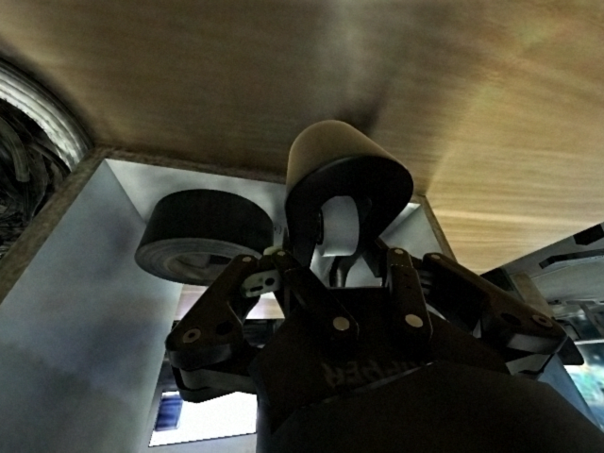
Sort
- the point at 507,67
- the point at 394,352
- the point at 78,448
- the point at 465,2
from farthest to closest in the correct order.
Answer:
the point at 78,448
the point at 507,67
the point at 465,2
the point at 394,352

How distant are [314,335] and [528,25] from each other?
20.2cm

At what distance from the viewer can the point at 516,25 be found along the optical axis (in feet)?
0.393

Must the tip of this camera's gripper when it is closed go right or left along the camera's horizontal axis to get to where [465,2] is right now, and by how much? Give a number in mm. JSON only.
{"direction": "right", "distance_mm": 67}

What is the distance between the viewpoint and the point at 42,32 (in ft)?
0.376

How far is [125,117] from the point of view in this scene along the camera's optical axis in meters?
0.154

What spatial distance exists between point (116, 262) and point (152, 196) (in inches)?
2.59

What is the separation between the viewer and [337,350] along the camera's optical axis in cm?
6.8

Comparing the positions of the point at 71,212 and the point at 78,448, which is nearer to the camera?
the point at 71,212

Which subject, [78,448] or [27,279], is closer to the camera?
[27,279]

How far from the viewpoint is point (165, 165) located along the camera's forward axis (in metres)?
0.172

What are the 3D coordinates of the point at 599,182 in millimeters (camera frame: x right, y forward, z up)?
(333, 234, 49)

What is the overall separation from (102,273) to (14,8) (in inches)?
6.38

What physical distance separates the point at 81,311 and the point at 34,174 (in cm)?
11.1

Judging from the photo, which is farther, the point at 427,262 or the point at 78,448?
the point at 78,448

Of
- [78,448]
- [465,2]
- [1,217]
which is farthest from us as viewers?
[1,217]

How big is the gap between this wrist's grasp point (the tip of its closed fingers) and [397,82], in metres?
0.117

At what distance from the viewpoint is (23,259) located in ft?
0.378

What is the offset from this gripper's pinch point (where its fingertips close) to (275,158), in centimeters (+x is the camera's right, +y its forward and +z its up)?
(-4.3, 1.7, 6.8)

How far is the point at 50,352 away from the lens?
0.133 metres

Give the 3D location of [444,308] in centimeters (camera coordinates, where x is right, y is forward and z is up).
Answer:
(7.7, 11.4, -4.4)

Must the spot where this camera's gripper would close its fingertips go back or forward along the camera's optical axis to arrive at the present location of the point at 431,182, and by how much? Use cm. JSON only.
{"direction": "forward", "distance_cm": 5.2}

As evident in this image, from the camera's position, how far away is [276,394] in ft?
0.187

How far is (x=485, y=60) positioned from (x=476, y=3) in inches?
1.38

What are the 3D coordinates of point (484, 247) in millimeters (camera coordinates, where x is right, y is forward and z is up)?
(314, 361, -36)

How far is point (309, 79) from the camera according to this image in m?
0.138

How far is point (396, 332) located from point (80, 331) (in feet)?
0.706
